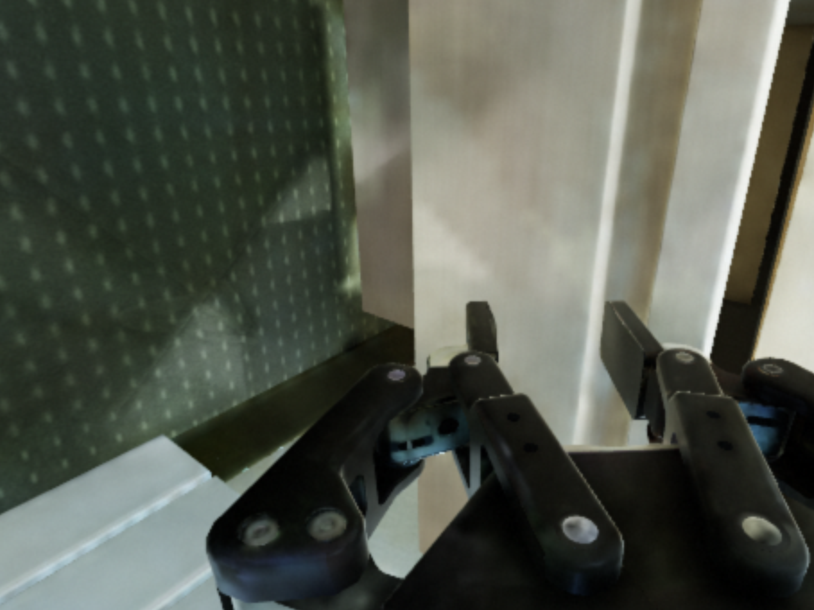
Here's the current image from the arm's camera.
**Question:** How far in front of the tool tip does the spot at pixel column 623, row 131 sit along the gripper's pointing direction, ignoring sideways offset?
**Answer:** 34 mm

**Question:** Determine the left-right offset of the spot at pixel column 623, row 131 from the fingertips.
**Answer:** 30 mm right

